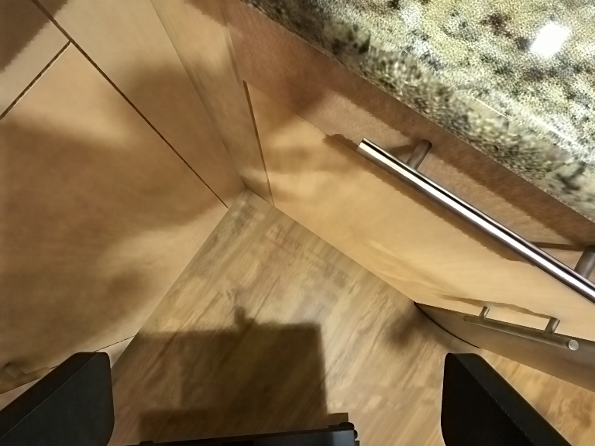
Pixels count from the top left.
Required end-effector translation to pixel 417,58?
right by 56mm / up by 101mm / forward by 65mm
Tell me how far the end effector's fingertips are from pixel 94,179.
365mm
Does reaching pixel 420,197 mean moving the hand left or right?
right
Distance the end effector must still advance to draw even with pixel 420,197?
226mm
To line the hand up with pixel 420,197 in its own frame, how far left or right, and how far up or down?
right by 121mm / up by 35mm
